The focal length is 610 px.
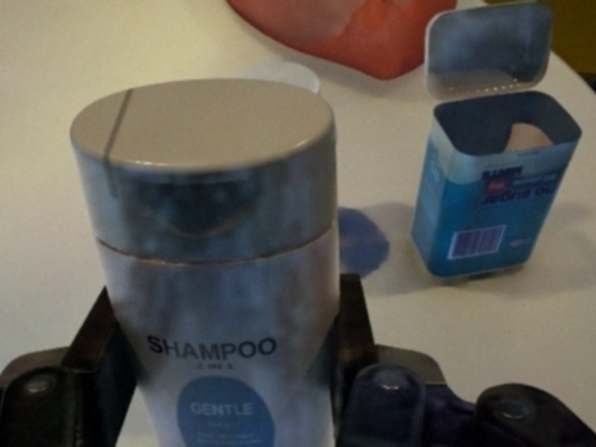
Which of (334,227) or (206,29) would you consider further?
(206,29)

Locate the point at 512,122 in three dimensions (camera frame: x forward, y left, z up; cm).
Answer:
(29.5, -10.3, 4.8)

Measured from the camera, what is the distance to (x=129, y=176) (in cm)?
9.3

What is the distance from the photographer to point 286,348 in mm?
118

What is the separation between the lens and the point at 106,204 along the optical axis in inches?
3.88

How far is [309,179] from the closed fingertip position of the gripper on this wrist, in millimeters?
58

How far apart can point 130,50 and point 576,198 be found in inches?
13.25

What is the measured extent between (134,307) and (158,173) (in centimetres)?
3.2

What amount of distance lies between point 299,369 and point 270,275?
28 millimetres

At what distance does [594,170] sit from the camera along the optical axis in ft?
1.222

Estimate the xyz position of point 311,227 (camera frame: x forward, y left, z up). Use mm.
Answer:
(103, -2, -1)

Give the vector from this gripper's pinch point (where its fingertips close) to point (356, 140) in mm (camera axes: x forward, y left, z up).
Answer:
(247, -53, 73)

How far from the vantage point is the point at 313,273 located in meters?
0.110

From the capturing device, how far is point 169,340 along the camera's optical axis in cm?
11.5

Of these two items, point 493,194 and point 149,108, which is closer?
point 149,108

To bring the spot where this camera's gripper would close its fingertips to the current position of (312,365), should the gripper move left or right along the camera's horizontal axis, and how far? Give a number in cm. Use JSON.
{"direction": "right", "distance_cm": 1.8}

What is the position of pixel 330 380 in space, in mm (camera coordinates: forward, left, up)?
(130, -7, -34)

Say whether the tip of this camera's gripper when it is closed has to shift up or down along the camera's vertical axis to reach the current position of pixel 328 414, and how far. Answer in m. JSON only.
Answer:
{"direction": "down", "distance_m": 0.024}

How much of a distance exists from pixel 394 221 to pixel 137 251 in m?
0.255

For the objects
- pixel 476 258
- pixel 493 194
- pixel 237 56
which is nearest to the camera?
pixel 493 194

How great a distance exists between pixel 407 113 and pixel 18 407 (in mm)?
356

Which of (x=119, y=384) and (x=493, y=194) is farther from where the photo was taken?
(x=493, y=194)

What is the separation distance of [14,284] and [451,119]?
0.234 metres

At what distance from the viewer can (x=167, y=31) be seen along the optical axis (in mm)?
493

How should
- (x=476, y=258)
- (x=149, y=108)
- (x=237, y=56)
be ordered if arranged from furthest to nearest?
(x=237, y=56) > (x=476, y=258) > (x=149, y=108)

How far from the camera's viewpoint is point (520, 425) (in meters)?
0.092

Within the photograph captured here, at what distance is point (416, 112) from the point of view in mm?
415
